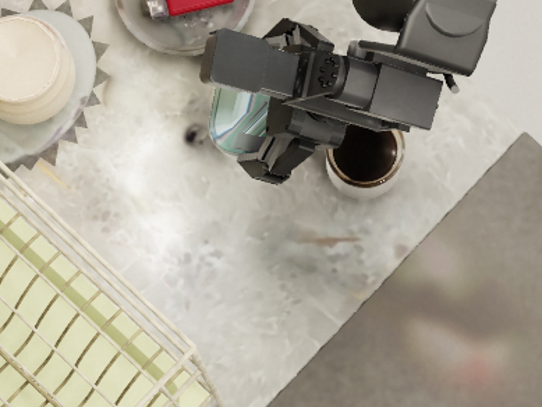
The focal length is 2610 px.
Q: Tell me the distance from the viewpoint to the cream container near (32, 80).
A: 2.30 m
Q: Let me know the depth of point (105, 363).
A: 2.23 m
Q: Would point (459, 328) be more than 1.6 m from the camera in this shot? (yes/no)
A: yes
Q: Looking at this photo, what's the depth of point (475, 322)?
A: 2.35 m
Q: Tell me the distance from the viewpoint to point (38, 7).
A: 2.40 m
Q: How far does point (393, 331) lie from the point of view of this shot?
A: 2.35 m
